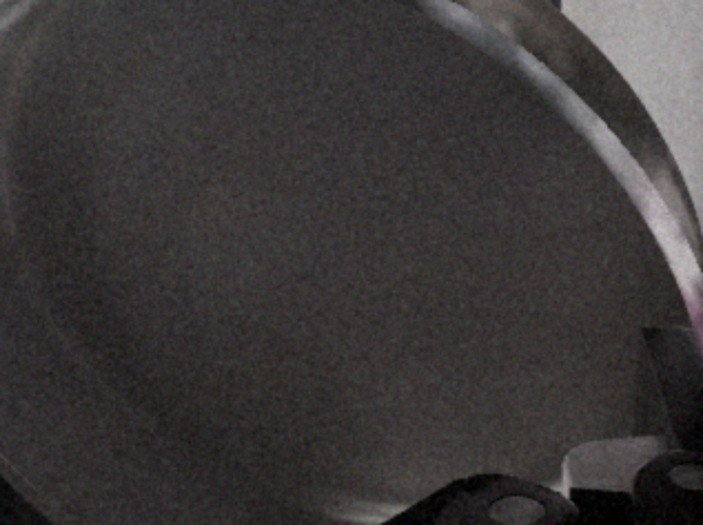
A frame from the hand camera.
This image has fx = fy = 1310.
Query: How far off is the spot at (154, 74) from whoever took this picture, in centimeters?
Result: 18.5 cm.
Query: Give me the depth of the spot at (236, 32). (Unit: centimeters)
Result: 17.6 cm.
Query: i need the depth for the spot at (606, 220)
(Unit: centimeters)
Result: 17.3 cm.
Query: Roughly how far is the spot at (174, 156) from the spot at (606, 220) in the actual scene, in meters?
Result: 0.063 m.
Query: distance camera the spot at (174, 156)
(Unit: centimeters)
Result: 19.3 cm.
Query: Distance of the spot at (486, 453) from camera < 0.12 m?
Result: No.
